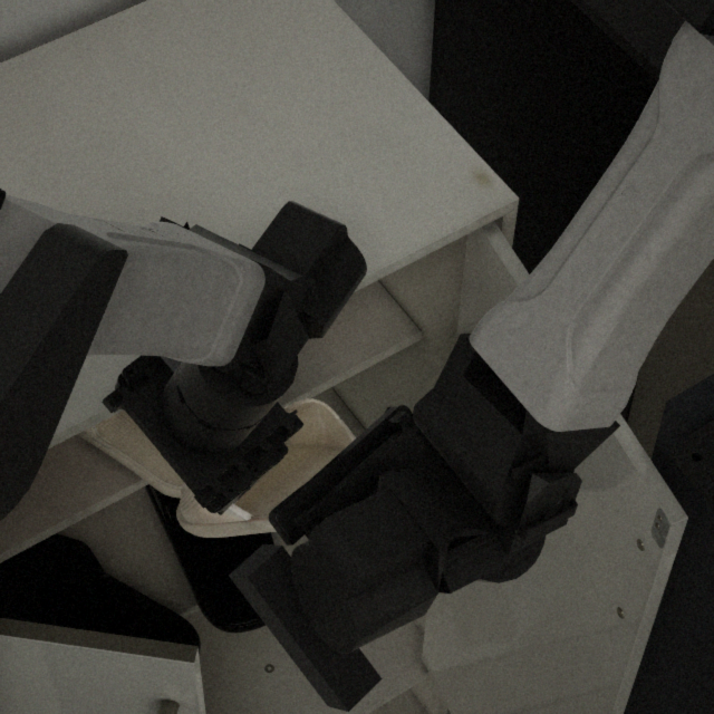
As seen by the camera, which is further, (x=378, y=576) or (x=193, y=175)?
(x=193, y=175)

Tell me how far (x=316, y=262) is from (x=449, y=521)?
0.636 feet

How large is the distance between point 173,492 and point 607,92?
0.464 metres

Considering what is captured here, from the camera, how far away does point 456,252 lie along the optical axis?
4.406 feet

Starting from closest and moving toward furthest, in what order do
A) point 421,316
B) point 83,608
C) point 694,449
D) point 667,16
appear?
point 694,449 < point 667,16 < point 421,316 < point 83,608

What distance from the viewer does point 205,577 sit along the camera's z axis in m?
1.593

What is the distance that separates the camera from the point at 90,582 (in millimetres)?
1590

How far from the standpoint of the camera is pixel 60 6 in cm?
133.3

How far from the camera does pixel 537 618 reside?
142.1 centimetres

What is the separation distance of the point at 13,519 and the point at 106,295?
704mm

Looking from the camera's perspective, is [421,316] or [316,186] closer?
[316,186]

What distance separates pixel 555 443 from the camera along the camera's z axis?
79.6cm

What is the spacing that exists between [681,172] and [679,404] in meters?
0.391

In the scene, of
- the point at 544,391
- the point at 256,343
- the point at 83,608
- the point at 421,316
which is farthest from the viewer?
the point at 83,608

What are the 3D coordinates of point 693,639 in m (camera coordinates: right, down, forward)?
(0.234, 0.197, 1.229)

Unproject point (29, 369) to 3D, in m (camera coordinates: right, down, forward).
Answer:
(-0.123, 0.005, 0.664)

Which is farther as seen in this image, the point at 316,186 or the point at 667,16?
the point at 667,16

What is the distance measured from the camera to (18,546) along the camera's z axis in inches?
53.11

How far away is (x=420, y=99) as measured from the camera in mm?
1299

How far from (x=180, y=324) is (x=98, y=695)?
0.368 metres

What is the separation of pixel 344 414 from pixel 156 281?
0.941m

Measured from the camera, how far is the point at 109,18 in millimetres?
1347

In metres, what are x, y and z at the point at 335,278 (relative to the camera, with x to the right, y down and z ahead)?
(-0.012, -0.044, 0.988)
